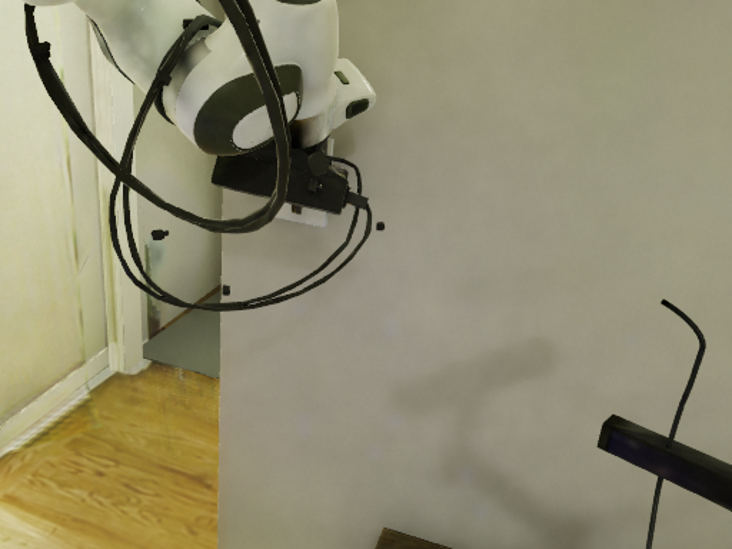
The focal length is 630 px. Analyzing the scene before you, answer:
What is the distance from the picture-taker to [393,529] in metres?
1.036

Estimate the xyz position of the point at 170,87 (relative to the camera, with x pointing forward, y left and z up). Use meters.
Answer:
(0.523, 0.163, 0.156)

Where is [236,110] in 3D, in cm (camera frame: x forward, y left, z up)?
(51.6, 10.7, 13.5)

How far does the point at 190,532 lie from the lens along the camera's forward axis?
1.946 meters

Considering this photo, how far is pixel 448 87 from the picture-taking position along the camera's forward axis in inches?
30.49

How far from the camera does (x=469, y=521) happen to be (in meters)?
0.985

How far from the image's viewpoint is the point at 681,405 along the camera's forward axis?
0.412 m

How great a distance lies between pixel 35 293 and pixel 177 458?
77.8 centimetres

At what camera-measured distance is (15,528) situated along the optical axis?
6.208ft

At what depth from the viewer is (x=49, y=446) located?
2.241m

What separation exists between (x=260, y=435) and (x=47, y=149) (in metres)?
1.601

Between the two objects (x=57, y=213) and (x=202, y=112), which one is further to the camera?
(x=57, y=213)

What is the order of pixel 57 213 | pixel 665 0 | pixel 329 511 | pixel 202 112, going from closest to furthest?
pixel 202 112
pixel 665 0
pixel 329 511
pixel 57 213

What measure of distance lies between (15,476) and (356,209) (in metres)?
1.988

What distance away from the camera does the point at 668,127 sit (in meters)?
0.717

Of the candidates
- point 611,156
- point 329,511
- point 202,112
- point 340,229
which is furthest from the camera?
point 329,511

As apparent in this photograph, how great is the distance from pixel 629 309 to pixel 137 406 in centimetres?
217.4

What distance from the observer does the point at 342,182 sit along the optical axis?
64.0 cm

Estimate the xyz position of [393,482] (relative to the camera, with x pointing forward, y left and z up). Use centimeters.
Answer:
(100.4, -4.5, -33.3)

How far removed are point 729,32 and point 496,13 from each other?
0.248 metres

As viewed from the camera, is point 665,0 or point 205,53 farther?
point 665,0

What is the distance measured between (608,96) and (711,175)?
148 mm

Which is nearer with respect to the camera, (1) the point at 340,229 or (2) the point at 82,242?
(1) the point at 340,229
